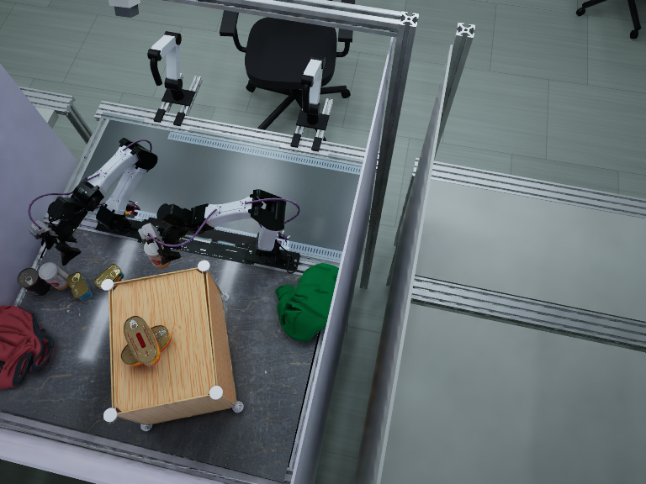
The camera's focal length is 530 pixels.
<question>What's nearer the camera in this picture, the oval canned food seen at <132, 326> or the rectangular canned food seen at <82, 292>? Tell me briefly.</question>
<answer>It's the oval canned food.</answer>
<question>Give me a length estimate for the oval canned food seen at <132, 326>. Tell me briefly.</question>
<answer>I make the oval canned food seen at <132, 326> about 0.16 meters.</answer>
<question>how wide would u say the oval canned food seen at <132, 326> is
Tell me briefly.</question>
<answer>0.08 meters</answer>
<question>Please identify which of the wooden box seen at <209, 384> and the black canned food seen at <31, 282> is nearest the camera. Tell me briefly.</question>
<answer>The closer one is the wooden box.</answer>
